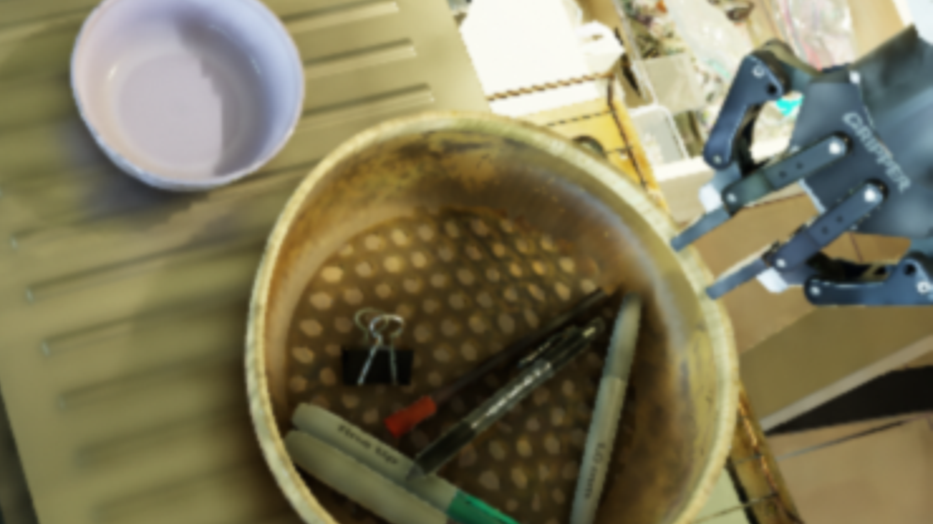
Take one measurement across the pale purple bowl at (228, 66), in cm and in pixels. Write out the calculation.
Real span ≈ 11.4 cm
Edge pixels: (88, 128), (287, 29)
Span in pixels = √((287 - 88)² + (128 - 29)²) = 222 px
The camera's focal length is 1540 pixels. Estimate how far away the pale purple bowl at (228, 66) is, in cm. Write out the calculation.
Depth = focal length · real span / span in pixels = 1540 · 11.4 / 222 = 79.1 cm
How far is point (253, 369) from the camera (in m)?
0.709
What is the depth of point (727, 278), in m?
0.718
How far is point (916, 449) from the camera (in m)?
2.171
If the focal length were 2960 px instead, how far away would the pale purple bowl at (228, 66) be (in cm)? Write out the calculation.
Depth = focal length · real span / span in pixels = 2960 · 11.4 / 222 = 152.0 cm
